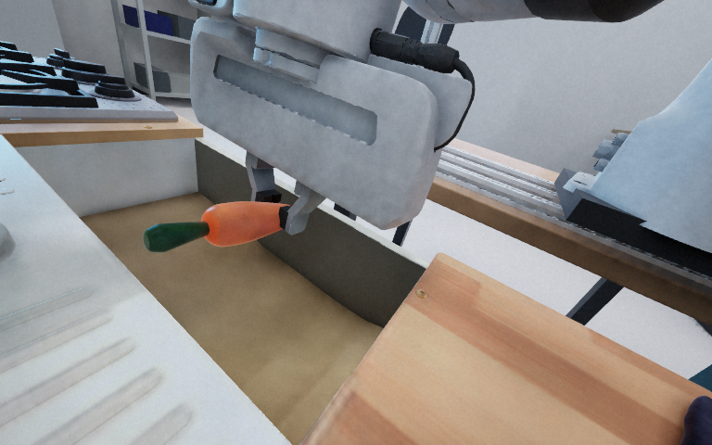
depth at the orange carrot at (x=228, y=231) = 16.2 cm
Distance (the orange carrot at (x=228, y=231), the surface at (x=556, y=359)) = 20.1 cm
the surface at (x=306, y=88) distance to camera = 15.0 cm
depth at the surface at (x=575, y=412) = 11.7 cm
